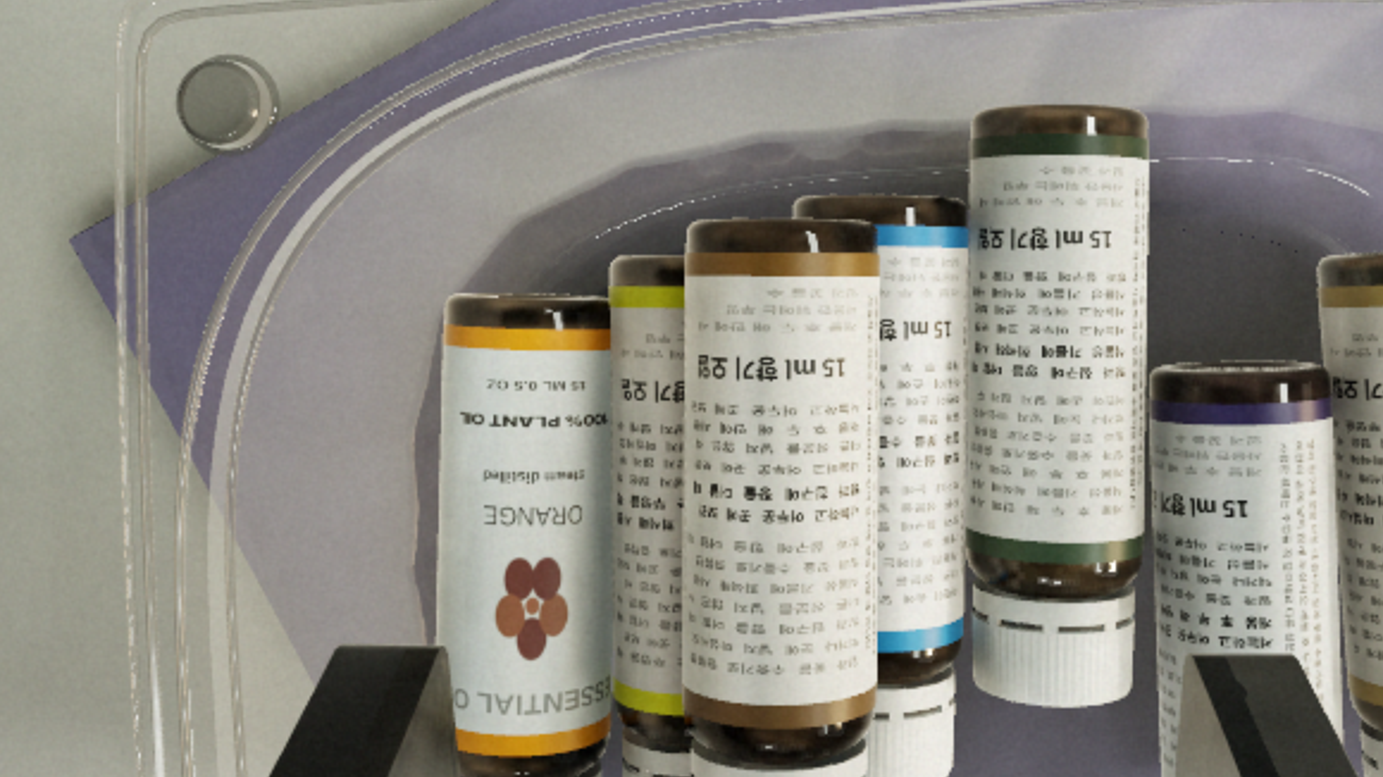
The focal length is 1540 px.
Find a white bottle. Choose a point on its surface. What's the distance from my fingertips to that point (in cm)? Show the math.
Where the fingertips would meet: at (818, 737), depth ≈ 11.6 cm
White bottle: at (819, 387), depth ≈ 17.9 cm
Ahead = object depth − fingertip depth = 17.9 − 11.6 = 6.3 cm
Right of the fingertips ≈ 0.0 cm
Down from the fingertips ≈ -2.2 cm
Total distance = √(ahead² + right² + down²) = √(6.3² + 0.0² + (-2.2)²) = 6.7 cm
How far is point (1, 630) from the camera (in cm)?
23.0
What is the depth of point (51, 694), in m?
0.23
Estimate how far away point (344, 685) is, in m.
0.10
